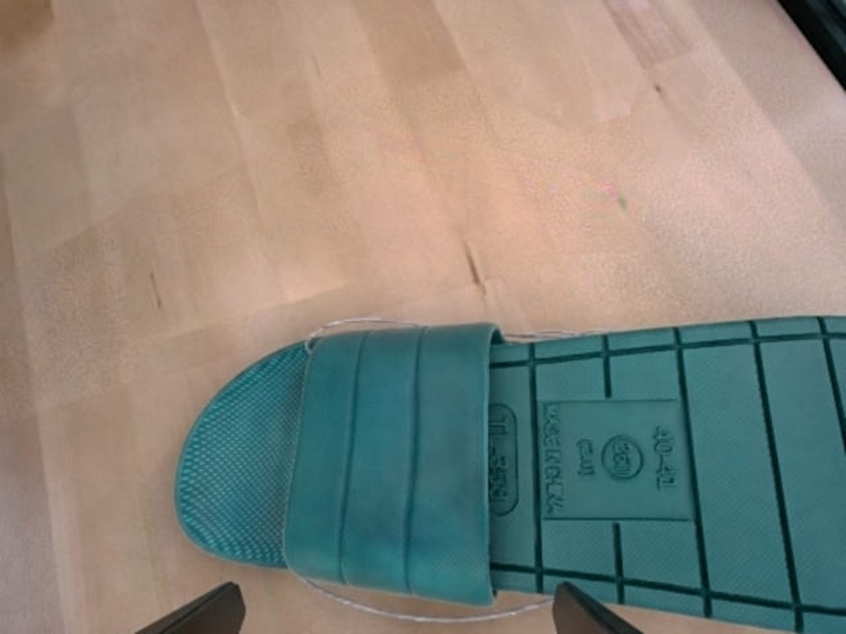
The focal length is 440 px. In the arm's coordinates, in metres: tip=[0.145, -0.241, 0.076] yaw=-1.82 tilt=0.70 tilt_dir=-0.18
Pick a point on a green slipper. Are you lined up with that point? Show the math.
Green slipper: pixel (332, 473)
Spot straight below the gripper: (411, 550)
Offset right in the picture ≈ -0.028 m
Offset up in the picture ≈ 0.023 m
Picture right, in the arm's axes = (cos(yaw), sin(yaw)) = (cos(-1.82), sin(-1.82)) = (-0.247, -0.969)
Picture up, in the arm's axes = (-sin(yaw), cos(yaw)) = (0.969, -0.247)
Move = offset right × picture right + offset up × picture up = -0.028 × (-0.247, -0.969) + 0.023 × (0.969, -0.247) = (0.029, 0.021) m
Target = tip + move = (0.145, -0.241) + (0.029, 0.021) = (0.174, -0.220) m
Length of the move = √(0.029² + 0.021²) = 0.036 m
Lined up (within 0.02 m)? 0.036 ≥ 0.02, so no
